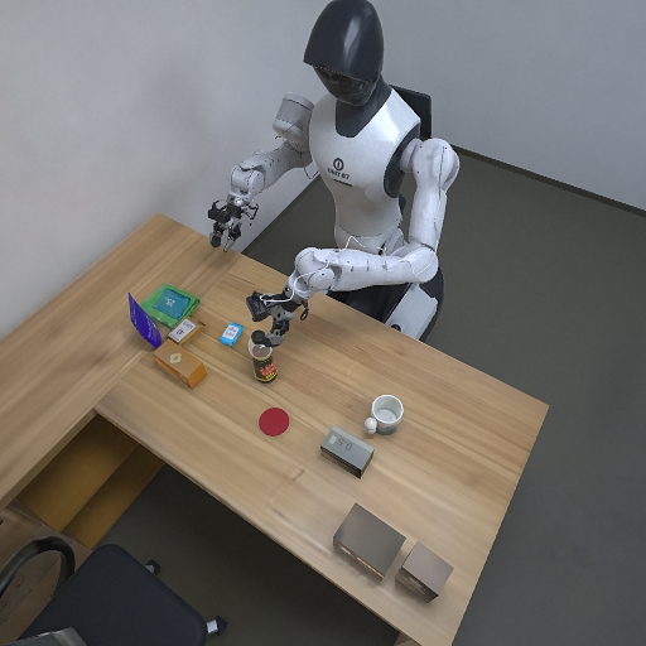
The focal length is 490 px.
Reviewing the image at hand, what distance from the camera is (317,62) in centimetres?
114.5

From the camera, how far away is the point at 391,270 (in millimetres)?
1345

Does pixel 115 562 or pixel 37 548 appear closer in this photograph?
pixel 37 548

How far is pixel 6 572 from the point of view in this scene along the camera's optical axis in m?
1.367

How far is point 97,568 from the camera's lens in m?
1.558

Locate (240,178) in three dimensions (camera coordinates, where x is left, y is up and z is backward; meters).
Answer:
(0.272, 0.476, -1.615)

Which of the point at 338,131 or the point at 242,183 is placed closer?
the point at 338,131

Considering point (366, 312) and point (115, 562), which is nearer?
point (115, 562)

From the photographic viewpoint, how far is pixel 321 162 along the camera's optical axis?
144.9 centimetres

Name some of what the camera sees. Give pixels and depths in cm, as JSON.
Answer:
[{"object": "black box", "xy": [346, 451], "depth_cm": 135.1}, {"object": "brown printed box", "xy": [364, 548], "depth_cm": 118.4}, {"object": "teal sachet", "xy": [176, 305], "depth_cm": 170.3}, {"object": "office chair", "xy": [110, 593], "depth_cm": 151.7}, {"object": "upright brown box", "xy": [429, 581], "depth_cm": 109.4}]

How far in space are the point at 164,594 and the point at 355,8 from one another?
1.699 m

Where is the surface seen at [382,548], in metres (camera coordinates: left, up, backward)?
(-0.145, -0.544, -1.184)

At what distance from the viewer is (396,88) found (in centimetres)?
146.3

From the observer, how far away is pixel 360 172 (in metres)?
1.395

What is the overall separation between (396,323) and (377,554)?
44.21 inches

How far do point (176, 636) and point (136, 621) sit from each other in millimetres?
130

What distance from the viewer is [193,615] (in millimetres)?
1486

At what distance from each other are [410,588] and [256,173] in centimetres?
128.9
